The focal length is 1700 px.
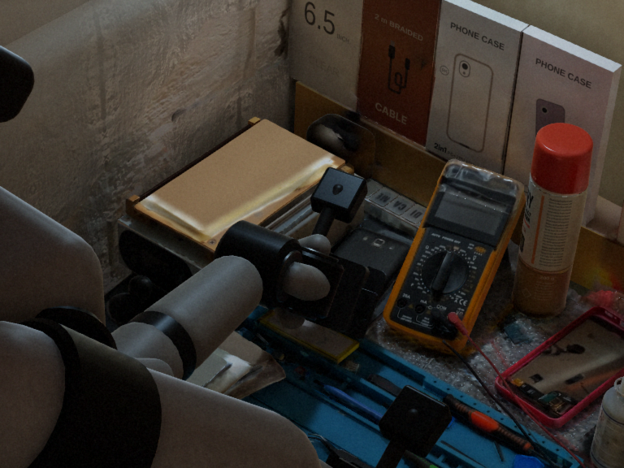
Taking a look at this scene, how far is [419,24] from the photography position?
1710 mm

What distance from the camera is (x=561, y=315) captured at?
170.2cm

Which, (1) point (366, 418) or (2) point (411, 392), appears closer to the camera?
(2) point (411, 392)

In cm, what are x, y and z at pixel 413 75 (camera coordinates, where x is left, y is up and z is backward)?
(-10.5, 16.4, -174.9)

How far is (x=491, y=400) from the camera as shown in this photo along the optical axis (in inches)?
63.20

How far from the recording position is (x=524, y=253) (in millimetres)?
1659

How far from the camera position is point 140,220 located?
168.1cm

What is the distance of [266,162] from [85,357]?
0.92 metres

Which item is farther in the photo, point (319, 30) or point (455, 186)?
point (319, 30)

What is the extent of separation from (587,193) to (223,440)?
2.848 feet

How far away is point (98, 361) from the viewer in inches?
32.59

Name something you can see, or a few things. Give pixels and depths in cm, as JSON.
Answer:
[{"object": "yellow multimeter", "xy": [470, 197], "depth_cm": 168.0}, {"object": "white case box", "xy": [483, 58], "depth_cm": 167.5}, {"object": "screen guard box", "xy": [318, 53], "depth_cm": 183.1}]

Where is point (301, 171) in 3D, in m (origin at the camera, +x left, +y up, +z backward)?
(0.010, 0.063, -1.722)

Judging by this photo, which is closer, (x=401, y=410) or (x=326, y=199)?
(x=401, y=410)

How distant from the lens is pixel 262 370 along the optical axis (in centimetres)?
159.2

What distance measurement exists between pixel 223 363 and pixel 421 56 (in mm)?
394

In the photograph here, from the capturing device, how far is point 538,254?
1.65 meters

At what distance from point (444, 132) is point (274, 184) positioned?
0.631 feet
